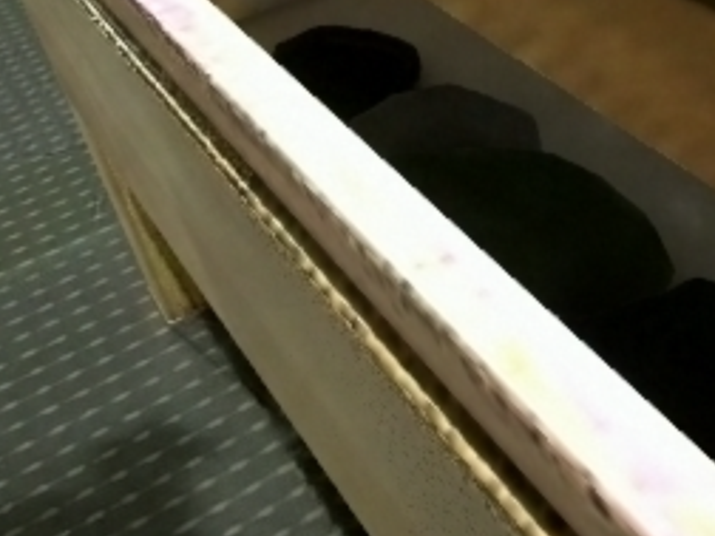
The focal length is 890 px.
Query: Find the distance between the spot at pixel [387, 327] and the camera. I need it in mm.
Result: 224 millimetres
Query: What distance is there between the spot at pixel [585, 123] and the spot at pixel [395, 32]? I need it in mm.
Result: 167 millimetres
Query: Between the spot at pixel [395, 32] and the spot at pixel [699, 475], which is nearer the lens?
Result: The spot at pixel [699, 475]
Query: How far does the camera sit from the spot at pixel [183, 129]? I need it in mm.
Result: 312 millimetres
